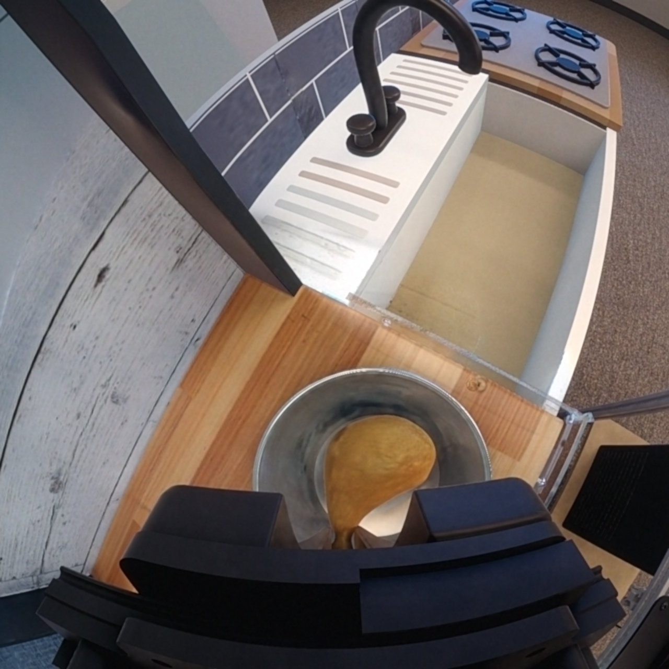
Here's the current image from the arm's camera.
Point (x=359, y=492) sits 138 millimeters from the camera.
The depth at point (x=385, y=540) is 96 millimeters.
With point (x=520, y=91) set to zero depth, point (x=662, y=211) sits at 402 millimeters.
The distance between the lens and point (x=438, y=502) is 42 millimeters.
Comparing point (x=472, y=491) and point (x=365, y=35), the more distant object is point (x=365, y=35).
The straight-line distance between point (x=359, y=492) and point (x=662, y=211) is 1274 millimeters.
From point (x=385, y=540) to point (x=438, y=502) it is 70 millimeters.
As the crow flies, point (x=520, y=91) to point (x=472, y=491) is 415 millimeters.
